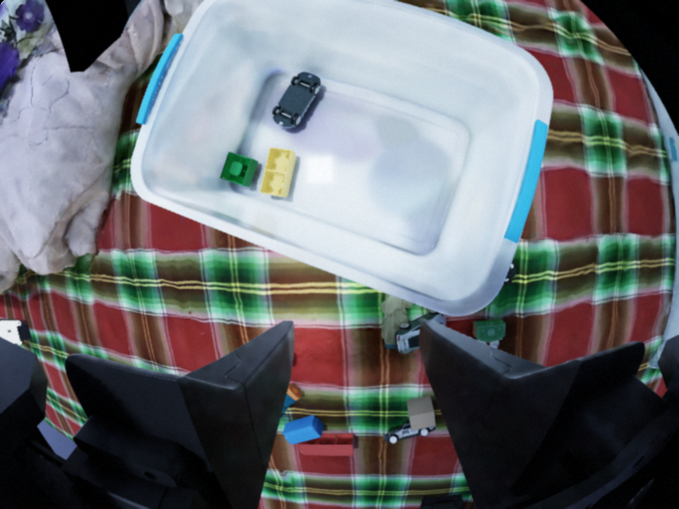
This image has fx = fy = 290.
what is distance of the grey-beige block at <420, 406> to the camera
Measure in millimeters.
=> about 271 millimeters
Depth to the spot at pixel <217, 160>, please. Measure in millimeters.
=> about 253 millimeters
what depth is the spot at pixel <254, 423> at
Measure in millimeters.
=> about 60 millimeters
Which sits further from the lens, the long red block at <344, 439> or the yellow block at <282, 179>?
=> the long red block
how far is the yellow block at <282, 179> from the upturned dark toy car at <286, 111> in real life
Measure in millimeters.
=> about 67 millimeters
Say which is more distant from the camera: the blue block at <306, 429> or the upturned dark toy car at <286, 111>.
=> the blue block
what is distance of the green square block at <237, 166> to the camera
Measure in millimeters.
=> about 258 millimeters
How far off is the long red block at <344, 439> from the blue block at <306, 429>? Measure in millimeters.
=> about 59 millimeters
